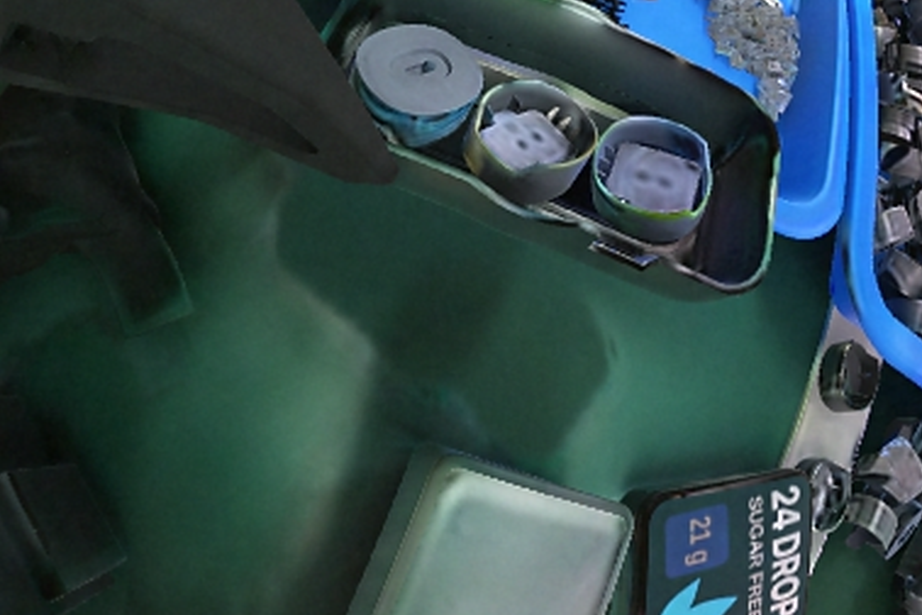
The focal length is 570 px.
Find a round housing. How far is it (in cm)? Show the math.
Location: (542, 150)
Opposite edges: (478, 107), (577, 173)
Size in the image = √((577 - 478)² + (173 - 107)²) = 119 px
Actual size ≈ 2.5 cm
Distance = focal length · actual size / size in the image = 570 · 2.5 / 119 = 12.0 cm
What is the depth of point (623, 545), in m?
0.111
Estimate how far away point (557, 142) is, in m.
0.123
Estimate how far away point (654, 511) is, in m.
0.139
